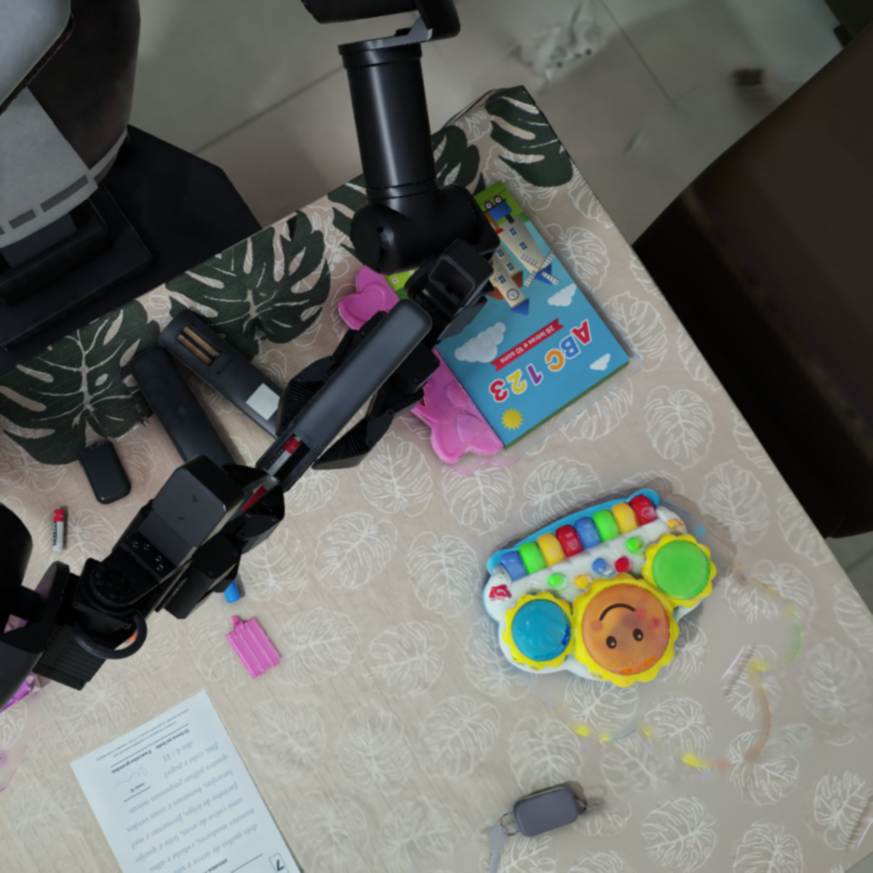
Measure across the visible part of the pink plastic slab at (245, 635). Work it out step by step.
Physical size ~ 6.7 cm
Endpoints: (232, 615), (268, 669)
Size in the image = sqrt((268 - 232)**2 + (669 - 615)**2) = 65 px
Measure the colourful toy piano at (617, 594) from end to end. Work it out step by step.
Physical size ~ 24.1 cm
Endpoints: (498, 640), (710, 559)
Size in the image = sqrt((710 - 498)**2 + (640 - 559)**2) = 227 px
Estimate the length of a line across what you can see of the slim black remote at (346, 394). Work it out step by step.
Physical size ~ 3.8 cm
Endpoints: (329, 379), (361, 407)
Size in the image = sqrt((361 - 329)**2 + (407 - 379)**2) = 43 px
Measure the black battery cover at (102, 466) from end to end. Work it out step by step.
Physical size ~ 6.6 cm
Endpoints: (92, 443), (117, 500)
Size in the image = sqrt((117 - 92)**2 + (500 - 443)**2) = 62 px
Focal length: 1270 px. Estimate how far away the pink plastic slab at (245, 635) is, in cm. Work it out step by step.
Distance = focal length * physical size / size in the image = 1270 * 6.7 / 65 = 130.9 cm
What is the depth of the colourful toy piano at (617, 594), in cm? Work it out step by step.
Distance = focal length * physical size / size in the image = 1270 * 24.1 / 227 = 134.8 cm
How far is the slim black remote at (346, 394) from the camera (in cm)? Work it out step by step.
Distance = focal length * physical size / size in the image = 1270 * 3.8 / 43 = 112.2 cm
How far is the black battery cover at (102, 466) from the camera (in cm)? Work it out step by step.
Distance = focal length * physical size / size in the image = 1270 * 6.6 / 62 = 135.2 cm
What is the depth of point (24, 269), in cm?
175.0
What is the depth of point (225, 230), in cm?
190.5
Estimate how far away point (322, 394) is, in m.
1.120
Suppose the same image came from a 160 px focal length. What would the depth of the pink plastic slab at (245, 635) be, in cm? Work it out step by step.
Distance = focal length * physical size / size in the image = 160 * 6.7 / 65 = 16.5 cm
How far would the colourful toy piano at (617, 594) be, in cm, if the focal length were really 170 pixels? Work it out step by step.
Distance = focal length * physical size / size in the image = 170 * 24.1 / 227 = 18.0 cm
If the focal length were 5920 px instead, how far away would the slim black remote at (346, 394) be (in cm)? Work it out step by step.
Distance = focal length * physical size / size in the image = 5920 * 3.8 / 43 = 523.2 cm
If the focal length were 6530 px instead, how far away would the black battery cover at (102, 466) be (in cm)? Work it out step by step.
Distance = focal length * physical size / size in the image = 6530 * 6.6 / 62 = 695.1 cm
